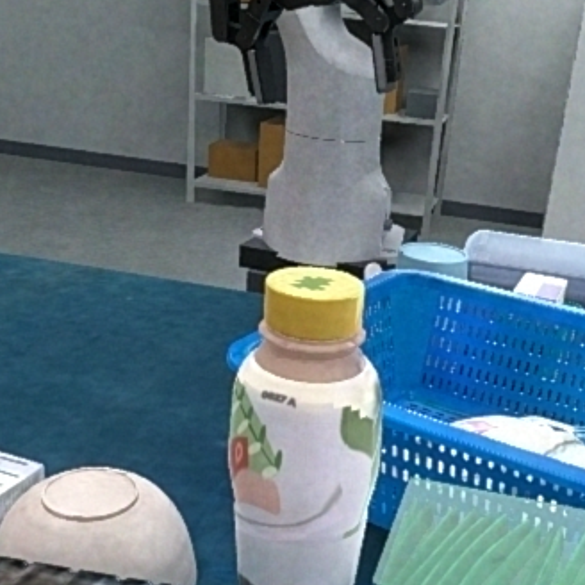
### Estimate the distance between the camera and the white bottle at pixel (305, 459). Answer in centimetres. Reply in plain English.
The distance from the camera to the white bottle at pixel (305, 459) is 34.2 centimeters.

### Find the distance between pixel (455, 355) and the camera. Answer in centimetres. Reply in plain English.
The camera is separated from pixel (455, 355) by 73.1 centimeters.

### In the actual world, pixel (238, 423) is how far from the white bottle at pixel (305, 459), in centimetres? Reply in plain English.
The direct distance between pixel (238, 423) and the white bottle at pixel (305, 459) works out to 3.3 centimeters.

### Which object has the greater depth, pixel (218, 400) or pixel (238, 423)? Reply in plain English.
Seen from the camera, of pixel (218, 400) and pixel (238, 423) the further one is pixel (218, 400).

